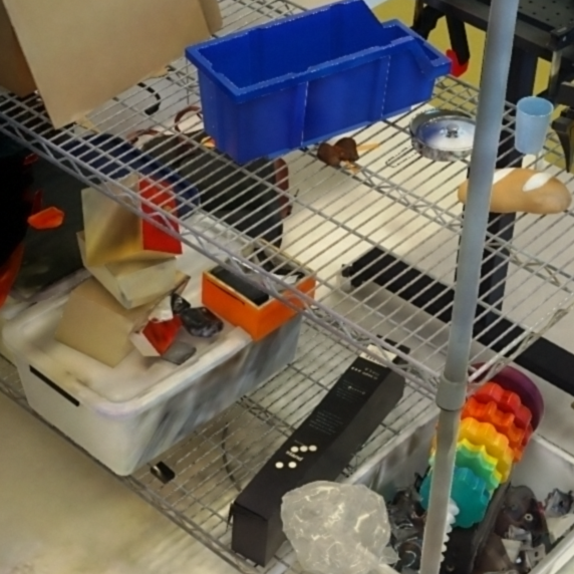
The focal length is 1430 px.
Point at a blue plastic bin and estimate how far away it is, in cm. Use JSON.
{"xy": [256, 99], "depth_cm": 187.2}
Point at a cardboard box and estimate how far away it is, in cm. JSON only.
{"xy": [124, 37], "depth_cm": 207.9}
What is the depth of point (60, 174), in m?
2.585
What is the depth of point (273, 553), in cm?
218.7
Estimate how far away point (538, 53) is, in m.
2.132
